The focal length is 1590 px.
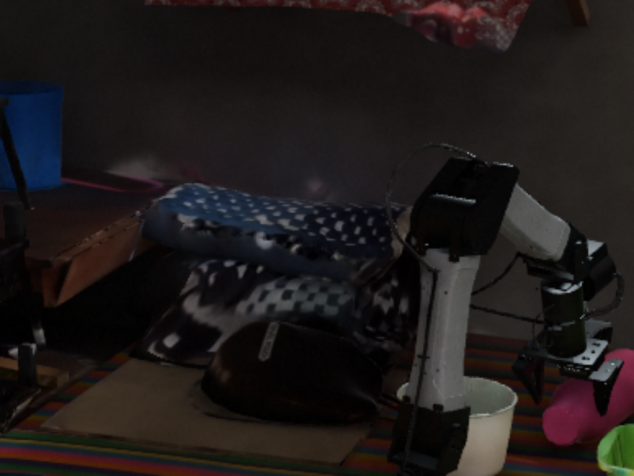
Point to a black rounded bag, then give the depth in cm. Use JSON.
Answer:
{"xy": [249, 370], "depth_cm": 236.8}

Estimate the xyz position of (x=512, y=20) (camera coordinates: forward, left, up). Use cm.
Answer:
(242.1, -29.9, 33.3)

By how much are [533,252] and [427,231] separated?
21.6cm

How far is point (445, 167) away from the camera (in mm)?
1988

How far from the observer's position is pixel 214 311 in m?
2.61

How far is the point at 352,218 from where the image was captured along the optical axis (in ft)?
8.50

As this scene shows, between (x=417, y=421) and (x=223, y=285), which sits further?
(x=223, y=285)

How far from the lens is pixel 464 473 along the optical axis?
7.019ft

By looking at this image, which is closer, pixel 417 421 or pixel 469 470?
pixel 417 421

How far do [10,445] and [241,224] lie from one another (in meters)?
0.54

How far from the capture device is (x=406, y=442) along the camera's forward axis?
6.494 ft

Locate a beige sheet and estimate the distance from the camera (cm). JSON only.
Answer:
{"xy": [190, 416], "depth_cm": 238.4}

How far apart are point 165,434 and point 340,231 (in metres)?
0.47

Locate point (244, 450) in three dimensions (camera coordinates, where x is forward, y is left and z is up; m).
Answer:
(2.249, 0.103, -0.300)

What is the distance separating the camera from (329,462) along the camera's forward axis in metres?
2.21

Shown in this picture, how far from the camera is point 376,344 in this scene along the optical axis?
2556 mm

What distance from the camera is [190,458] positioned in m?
2.23

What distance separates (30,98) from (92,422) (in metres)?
0.70
